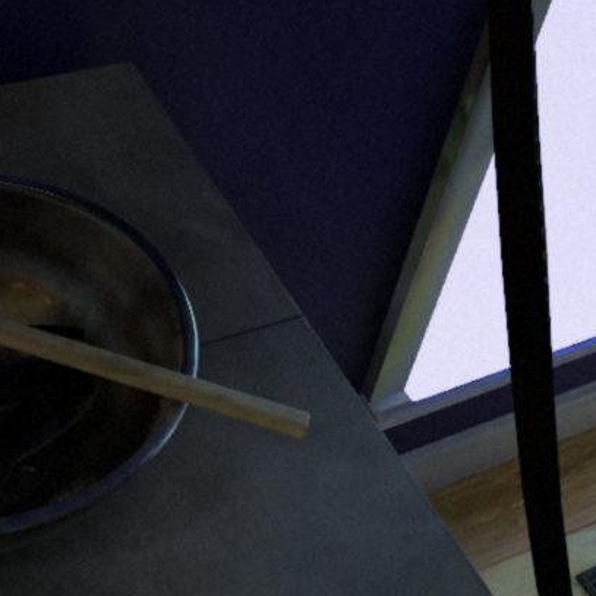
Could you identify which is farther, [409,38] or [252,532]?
[409,38]

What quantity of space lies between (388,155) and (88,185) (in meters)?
0.40

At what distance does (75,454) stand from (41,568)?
59mm

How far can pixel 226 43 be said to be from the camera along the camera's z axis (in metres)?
0.88

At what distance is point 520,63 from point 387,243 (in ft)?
3.23

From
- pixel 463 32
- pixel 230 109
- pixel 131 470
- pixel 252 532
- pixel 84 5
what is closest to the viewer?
pixel 131 470

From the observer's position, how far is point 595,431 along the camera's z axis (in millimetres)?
1672

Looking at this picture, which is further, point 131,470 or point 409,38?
point 409,38

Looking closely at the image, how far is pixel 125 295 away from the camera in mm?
598

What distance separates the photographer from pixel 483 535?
1.53 metres

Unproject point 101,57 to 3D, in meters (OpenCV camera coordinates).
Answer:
(-0.124, -0.151, 0.828)

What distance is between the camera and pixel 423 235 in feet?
3.77

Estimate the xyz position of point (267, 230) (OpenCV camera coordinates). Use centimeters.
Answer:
(-2.5, -5.4, 104.7)

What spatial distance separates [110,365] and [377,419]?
80.4cm

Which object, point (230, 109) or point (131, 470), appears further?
point (230, 109)

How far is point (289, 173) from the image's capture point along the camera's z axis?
3.311ft

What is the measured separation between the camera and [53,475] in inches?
22.78

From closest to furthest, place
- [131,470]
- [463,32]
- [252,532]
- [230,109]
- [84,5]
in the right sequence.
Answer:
1. [131,470]
2. [252,532]
3. [84,5]
4. [230,109]
5. [463,32]

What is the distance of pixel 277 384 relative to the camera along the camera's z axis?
64.1 centimetres

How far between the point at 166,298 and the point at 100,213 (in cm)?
5.4

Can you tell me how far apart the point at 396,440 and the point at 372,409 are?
148 millimetres

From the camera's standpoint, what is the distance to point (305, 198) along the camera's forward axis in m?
1.04

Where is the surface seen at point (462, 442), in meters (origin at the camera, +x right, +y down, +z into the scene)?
(0.190, 0.168, 1.510)
